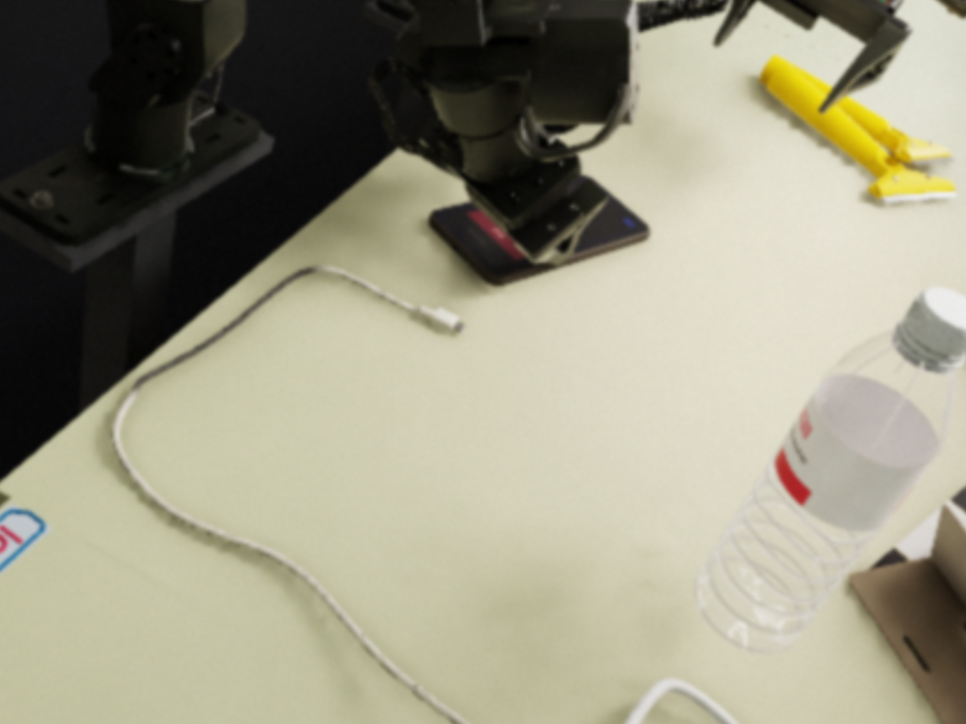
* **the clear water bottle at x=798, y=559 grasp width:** 63 millimeters
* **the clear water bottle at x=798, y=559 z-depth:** 572 millimeters
